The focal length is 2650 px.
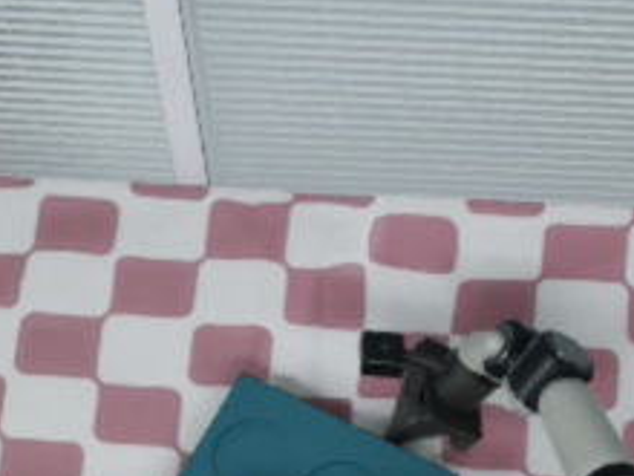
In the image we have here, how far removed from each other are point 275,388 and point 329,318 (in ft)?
0.448

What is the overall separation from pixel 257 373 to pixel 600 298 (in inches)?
14.14

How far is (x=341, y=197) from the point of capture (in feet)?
9.081

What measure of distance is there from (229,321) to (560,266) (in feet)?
1.133

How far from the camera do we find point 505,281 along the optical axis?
8.922 ft

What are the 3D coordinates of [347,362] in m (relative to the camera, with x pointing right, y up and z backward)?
(0.031, -0.126, -2.688)

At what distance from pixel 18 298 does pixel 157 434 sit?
21.1 cm

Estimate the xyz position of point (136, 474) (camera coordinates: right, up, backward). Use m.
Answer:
(-0.180, -0.236, -2.645)

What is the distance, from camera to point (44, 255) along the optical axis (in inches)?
108.43

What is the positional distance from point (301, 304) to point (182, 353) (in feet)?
0.430

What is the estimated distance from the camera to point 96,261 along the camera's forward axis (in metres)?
2.750

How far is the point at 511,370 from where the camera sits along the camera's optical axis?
2422mm

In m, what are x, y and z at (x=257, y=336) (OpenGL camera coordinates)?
(-0.060, -0.100, -2.704)

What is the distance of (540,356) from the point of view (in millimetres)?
2395

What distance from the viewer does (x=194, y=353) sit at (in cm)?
269.9

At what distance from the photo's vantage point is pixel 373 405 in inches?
104.97

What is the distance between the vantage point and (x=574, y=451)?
2320mm
